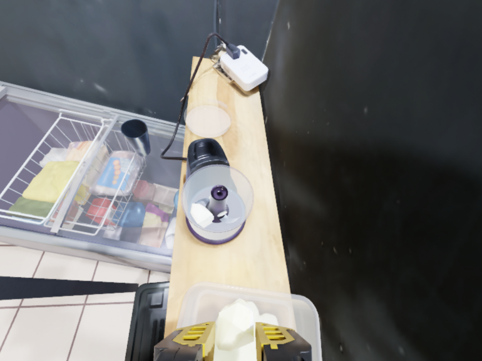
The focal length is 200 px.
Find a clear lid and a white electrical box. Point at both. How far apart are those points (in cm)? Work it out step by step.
Clear lid: at (206, 126), depth: about 45.9 cm
White electrical box: at (248, 64), depth: about 50.0 cm
Difference in the image plane: about 19.6 cm
Depth difference = 50.0 - 45.9 = 4.1 cm
Straight-line distance = sqrt(difference in the image plane^2 + depth difference^2) = sqrt(19.6^2 + 4.1^2) = 20.0 cm
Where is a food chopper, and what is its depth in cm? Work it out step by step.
Location: (199, 172)
Opposite edges: (217, 142), (217, 246)
Size in the image = 246 - 142 = 104 px
True size: about 16.4 cm
Distance = focal length * true size / size in the image = 200 * 16.4 / 104 = 31.5 cm
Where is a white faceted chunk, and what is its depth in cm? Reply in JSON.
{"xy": [204, 218], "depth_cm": 29.3}
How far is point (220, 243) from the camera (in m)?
0.312
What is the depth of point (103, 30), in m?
0.598
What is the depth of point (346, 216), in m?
0.220
